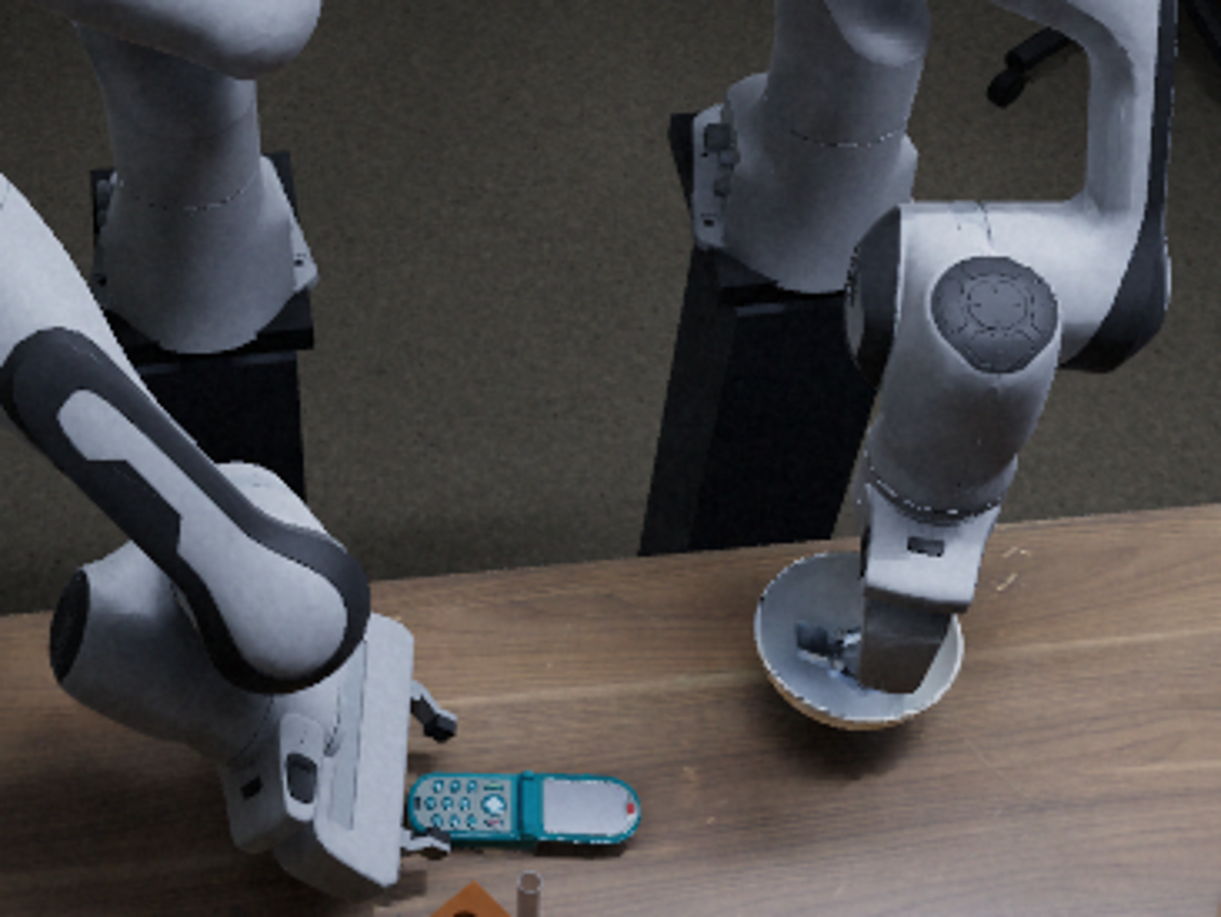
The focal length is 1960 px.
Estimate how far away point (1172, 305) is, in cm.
273.9
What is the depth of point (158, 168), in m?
1.417
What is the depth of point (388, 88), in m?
3.015
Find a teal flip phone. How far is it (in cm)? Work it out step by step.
Position in the image: (458, 811)
Opposite edges: (407, 810), (639, 810)
Size in the image = 639 − 407 = 232 px
Physical size ≈ 15.8 cm
Depth = focal length × physical size / size in the image = 1960 × 15.8 / 232 = 133.5 cm
